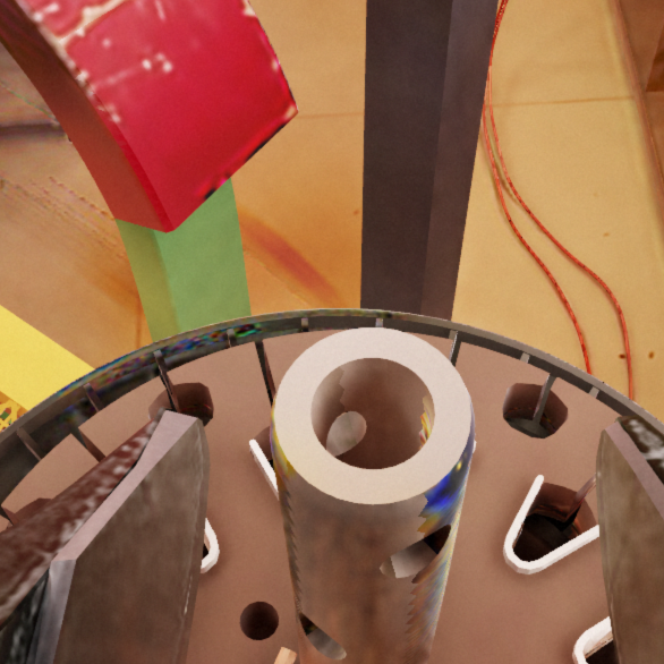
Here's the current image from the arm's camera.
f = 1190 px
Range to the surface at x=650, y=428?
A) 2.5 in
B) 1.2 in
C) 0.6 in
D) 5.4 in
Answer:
D) 5.4 in
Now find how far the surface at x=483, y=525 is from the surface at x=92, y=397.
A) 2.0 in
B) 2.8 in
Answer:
B) 2.8 in
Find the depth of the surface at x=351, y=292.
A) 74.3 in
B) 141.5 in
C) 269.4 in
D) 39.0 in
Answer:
D) 39.0 in
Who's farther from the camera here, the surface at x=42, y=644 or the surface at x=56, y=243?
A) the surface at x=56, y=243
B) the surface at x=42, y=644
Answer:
A) the surface at x=56, y=243
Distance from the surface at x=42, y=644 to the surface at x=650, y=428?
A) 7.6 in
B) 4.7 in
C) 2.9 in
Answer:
C) 2.9 in
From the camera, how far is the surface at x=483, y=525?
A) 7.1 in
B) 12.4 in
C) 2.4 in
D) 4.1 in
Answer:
A) 7.1 in
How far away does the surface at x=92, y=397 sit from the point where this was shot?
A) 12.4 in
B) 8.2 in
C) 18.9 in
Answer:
B) 8.2 in
